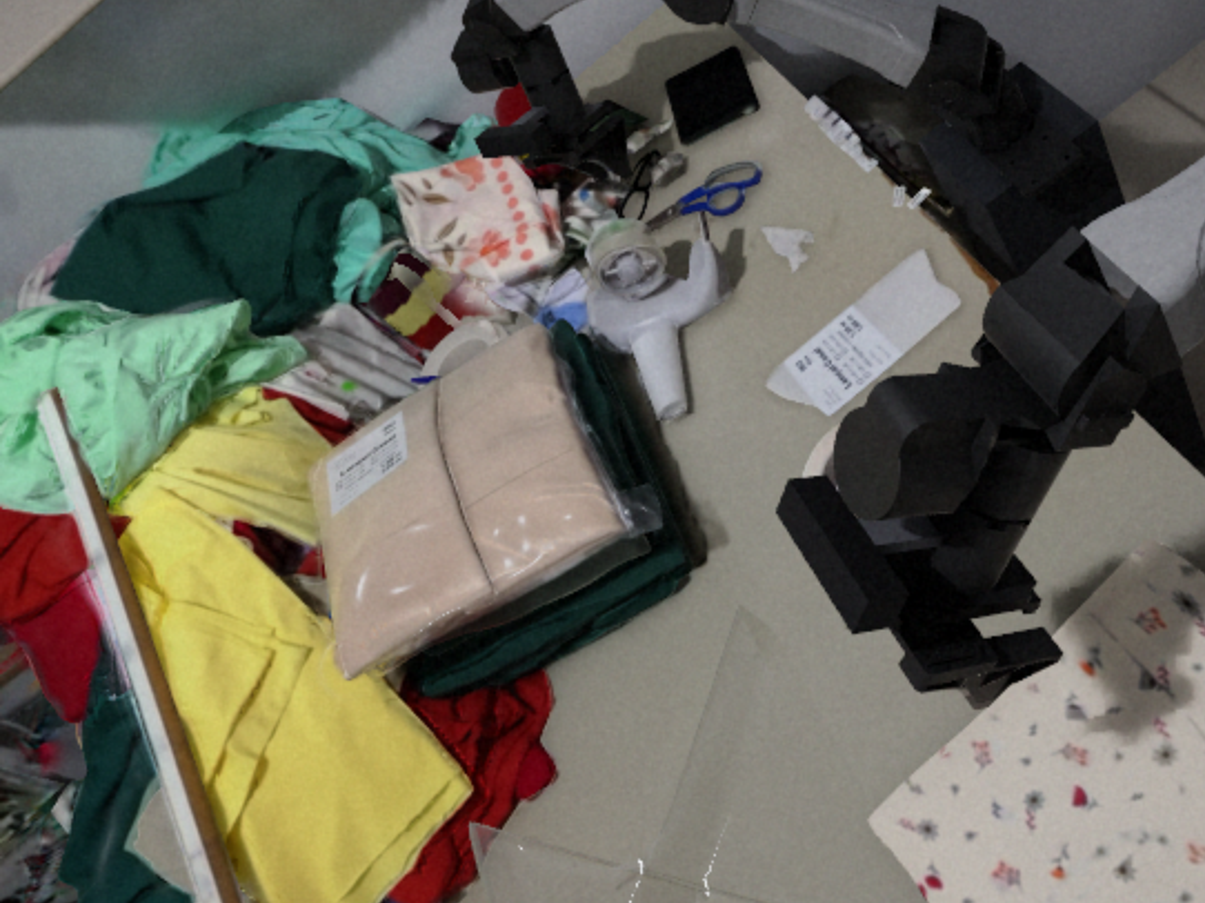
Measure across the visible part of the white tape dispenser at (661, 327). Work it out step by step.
Actual size: about 20.7 cm
Opposite edges: (653, 233), (669, 419)
Apparent size = sqrt((669 - 653)^2 + (419 - 233)^2) = 187 px
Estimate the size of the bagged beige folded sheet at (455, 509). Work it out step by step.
Actual size: about 28.3 cm
Opposite edges: (327, 578), (589, 438)
Apparent size = sqrt((589 - 327)^2 + (578 - 438)^2) = 297 px
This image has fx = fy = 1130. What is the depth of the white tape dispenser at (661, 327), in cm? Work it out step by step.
Distance = focal length * actual size / apparent size = 1130 * 20.7 / 187 = 125.1 cm
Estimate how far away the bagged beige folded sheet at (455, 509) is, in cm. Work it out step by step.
Distance = focal length * actual size / apparent size = 1130 * 28.3 / 297 = 107.7 cm
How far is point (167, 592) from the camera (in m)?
1.071
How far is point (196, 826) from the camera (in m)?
0.968
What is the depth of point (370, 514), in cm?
108.1
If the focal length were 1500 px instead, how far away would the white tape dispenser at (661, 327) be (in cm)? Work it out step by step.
Distance = focal length * actual size / apparent size = 1500 * 20.7 / 187 = 166.0 cm
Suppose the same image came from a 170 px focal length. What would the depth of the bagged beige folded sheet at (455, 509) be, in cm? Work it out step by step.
Distance = focal length * actual size / apparent size = 170 * 28.3 / 297 = 16.2 cm
